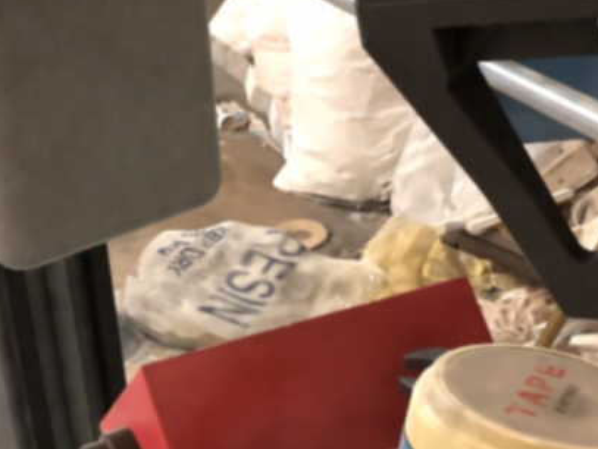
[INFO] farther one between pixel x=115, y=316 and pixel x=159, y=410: Pixel x=115, y=316.
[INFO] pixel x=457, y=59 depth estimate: 234 millimetres.
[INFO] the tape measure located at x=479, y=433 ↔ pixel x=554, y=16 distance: 88 millimetres.
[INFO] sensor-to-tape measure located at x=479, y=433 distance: 256 millimetres.
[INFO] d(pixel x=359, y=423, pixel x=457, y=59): 145 millimetres.
